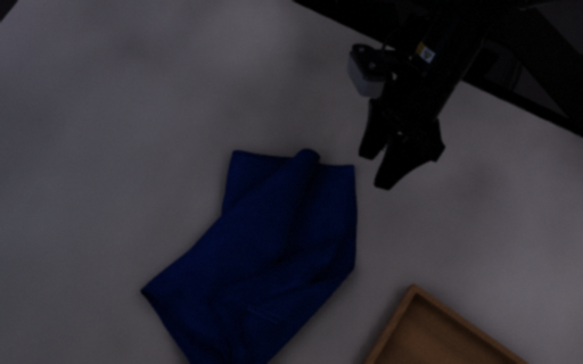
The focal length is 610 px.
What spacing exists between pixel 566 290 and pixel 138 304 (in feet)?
1.811

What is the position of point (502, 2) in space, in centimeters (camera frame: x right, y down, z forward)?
(20.2, -17.1, 57.9)

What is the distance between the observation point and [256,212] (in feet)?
2.461

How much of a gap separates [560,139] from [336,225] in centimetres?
37.3

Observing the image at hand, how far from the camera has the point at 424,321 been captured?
0.753 meters

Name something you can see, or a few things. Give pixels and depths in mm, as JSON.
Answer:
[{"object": "blue towel", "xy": [261, 269], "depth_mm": 733}, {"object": "wooden tray wall", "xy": [459, 320], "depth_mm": 742}]

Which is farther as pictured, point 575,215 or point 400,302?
point 575,215

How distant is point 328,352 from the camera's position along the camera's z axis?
0.731 meters

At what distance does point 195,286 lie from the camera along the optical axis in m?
0.719

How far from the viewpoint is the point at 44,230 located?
2.413 ft

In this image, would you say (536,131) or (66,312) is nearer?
(66,312)

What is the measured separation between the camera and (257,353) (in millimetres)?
694

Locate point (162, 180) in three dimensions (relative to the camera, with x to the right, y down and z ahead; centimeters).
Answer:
(-16.6, -0.2, 78.0)

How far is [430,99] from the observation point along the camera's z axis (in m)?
0.639

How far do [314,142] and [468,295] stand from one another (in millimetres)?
284

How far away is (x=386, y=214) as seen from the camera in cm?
80.7

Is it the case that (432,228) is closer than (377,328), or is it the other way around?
(377,328)

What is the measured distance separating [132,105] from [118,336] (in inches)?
11.89
